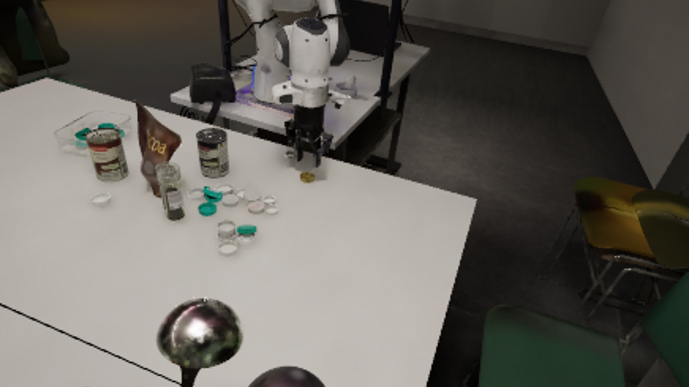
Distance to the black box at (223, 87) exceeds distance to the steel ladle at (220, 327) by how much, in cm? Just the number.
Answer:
99.3
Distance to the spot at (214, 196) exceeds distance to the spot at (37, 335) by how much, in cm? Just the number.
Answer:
31.8
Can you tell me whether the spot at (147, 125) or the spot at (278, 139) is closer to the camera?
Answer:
spot at (147, 125)
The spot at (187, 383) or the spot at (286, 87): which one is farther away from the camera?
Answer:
spot at (286, 87)
